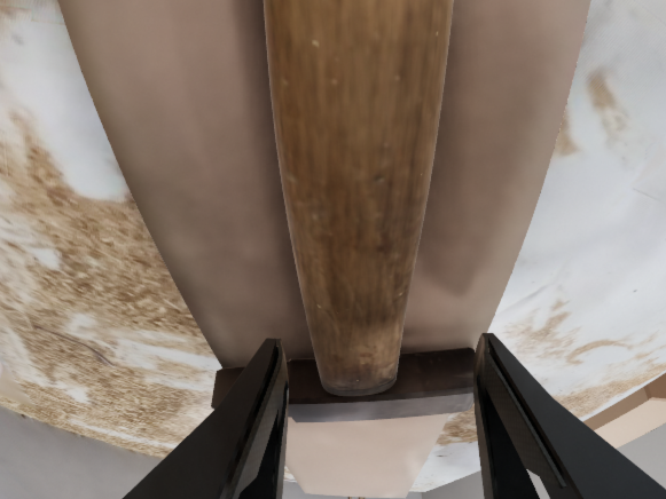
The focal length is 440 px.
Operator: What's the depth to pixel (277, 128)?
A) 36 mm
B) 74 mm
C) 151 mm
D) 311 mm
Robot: B)
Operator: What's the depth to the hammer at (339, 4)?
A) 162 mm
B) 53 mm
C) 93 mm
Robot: B)
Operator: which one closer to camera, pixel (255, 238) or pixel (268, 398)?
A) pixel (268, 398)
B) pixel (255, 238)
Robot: A)
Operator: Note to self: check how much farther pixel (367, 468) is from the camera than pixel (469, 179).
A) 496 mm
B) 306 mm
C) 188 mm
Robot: C)
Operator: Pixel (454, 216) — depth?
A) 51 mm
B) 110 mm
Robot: B)
